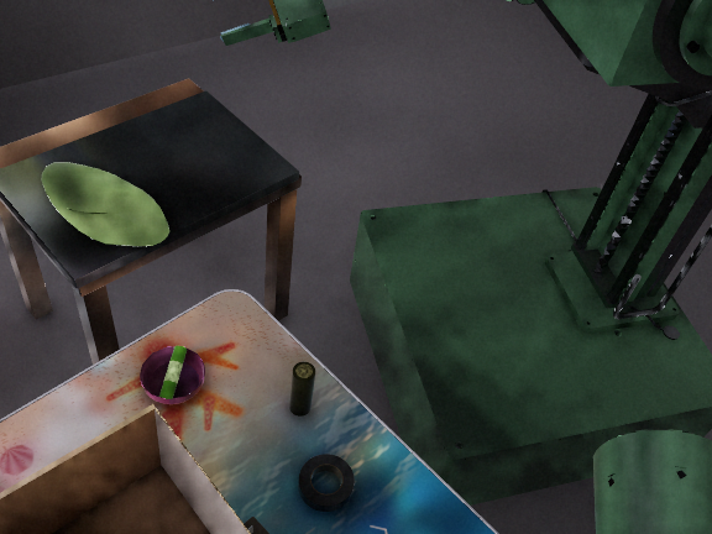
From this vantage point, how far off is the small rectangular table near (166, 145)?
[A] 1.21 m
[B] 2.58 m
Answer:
A
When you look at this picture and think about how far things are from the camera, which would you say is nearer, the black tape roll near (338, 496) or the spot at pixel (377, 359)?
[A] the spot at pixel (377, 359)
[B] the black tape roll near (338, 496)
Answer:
B
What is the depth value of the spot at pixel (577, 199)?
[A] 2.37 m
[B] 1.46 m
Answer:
B
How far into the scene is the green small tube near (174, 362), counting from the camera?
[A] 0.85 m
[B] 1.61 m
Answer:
A
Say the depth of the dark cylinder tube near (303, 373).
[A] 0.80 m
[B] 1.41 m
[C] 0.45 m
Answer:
A
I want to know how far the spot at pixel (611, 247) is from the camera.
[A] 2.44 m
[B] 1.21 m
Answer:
B
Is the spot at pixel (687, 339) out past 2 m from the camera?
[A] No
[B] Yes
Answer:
A
